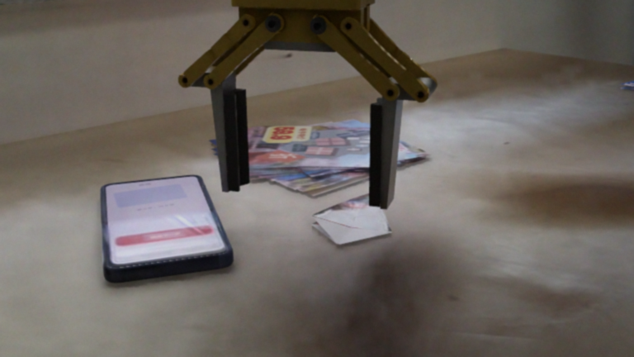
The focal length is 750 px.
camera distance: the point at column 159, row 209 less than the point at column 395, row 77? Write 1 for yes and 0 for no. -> 0
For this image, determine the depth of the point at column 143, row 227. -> Roughly 19.9 in
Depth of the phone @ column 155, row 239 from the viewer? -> Roughly 19.2 in
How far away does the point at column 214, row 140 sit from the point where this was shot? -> Roughly 28.5 in
